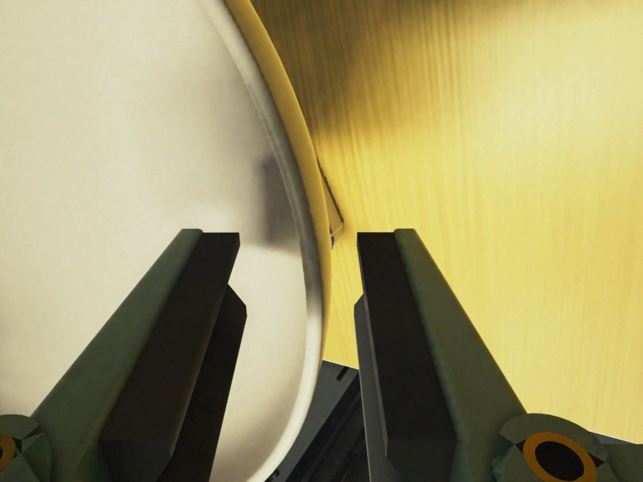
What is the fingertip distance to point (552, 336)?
approximately 30.8 centimetres

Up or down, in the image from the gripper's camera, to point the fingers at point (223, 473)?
down

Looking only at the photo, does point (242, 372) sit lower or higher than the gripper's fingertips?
lower

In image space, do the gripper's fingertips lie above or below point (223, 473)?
above

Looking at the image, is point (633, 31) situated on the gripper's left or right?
right

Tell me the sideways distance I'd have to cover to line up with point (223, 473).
left 2.5 centimetres

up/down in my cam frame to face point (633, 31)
up

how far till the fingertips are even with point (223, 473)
approximately 0.7 centimetres

